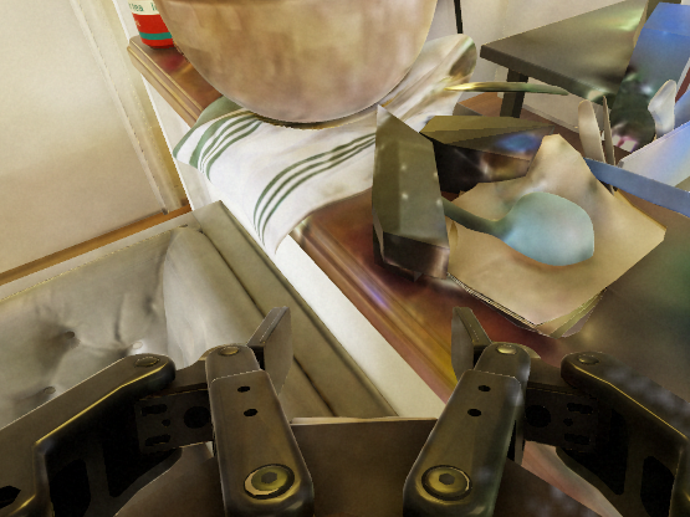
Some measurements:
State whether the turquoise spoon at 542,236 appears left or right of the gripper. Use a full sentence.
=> The turquoise spoon is positioned to the gripper's right.
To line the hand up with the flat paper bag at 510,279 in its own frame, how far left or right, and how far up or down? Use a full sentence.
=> Aligning the claw with the flat paper bag at 510,279 in gripper coordinates takes 89 millimeters right and 15 millimeters down.
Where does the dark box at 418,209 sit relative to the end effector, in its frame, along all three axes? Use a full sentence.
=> My fingers reach the dark box once I move 29 millimeters right, 30 millimeters up and 138 millimeters forward.
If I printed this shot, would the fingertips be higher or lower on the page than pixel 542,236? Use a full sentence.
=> In the shot, the fingertips appear lower than pixel 542,236.
